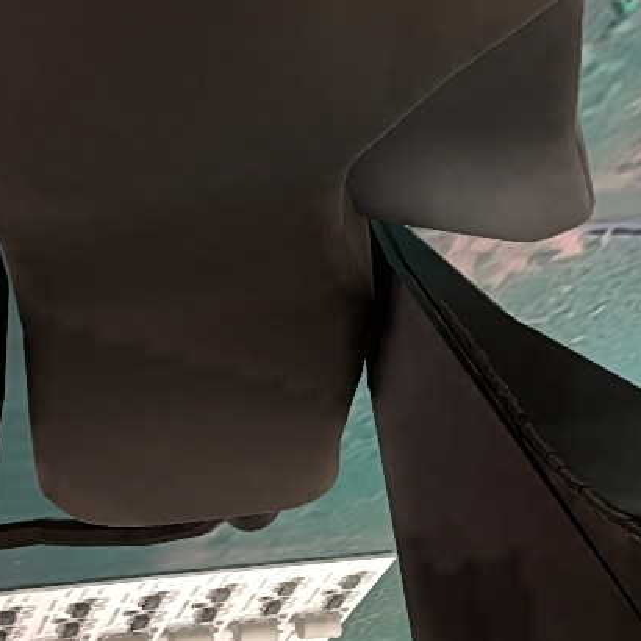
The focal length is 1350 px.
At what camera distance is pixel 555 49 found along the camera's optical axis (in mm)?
107

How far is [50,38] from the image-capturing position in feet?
0.30

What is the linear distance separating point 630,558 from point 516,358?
3.3cm

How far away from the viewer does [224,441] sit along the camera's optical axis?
0.15m

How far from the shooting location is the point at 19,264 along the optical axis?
4.56 inches

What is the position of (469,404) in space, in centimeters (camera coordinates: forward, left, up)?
(10.0, -1.1, -0.6)

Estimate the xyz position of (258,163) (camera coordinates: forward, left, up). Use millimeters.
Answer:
(104, 5, 12)

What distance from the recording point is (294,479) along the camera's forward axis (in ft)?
0.52

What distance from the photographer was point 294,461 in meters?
0.15

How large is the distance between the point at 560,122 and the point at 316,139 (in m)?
0.03

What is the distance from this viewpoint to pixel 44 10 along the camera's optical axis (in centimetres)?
8.8

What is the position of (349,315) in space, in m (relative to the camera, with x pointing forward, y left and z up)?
(0.126, -0.003, 0.001)

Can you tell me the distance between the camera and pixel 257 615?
36.2 cm

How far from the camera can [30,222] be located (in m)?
0.11
